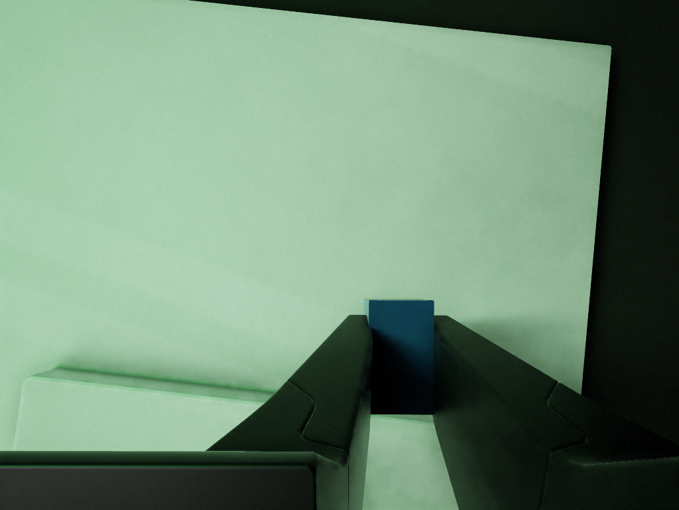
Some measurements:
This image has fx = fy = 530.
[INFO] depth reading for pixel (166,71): 158 mm.
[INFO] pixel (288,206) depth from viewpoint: 155 mm.
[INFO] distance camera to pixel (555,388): 72 mm.
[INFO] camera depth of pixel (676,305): 159 mm.
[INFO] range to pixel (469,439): 80 mm.
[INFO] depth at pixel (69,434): 138 mm.
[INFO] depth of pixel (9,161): 156 mm.
